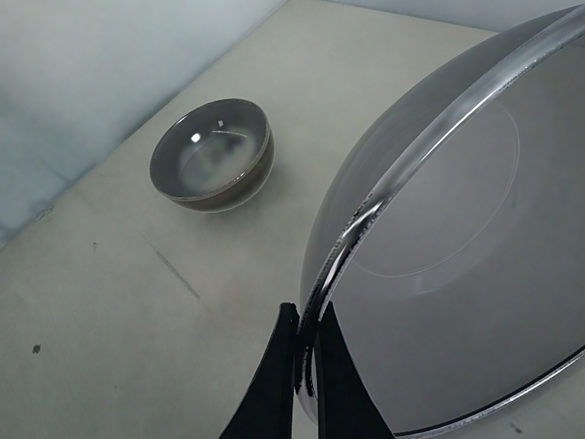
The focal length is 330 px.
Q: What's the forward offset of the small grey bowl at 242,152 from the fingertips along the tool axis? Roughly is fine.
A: About 27 cm along the axis.
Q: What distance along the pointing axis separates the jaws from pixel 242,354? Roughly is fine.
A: 8 cm in the pointing direction.
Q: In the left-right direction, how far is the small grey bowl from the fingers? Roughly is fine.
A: Roughly 7 cm left.
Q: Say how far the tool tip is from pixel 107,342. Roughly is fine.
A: Estimated at 30 cm.
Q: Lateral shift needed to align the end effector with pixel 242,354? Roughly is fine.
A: Estimate: 6 cm left.
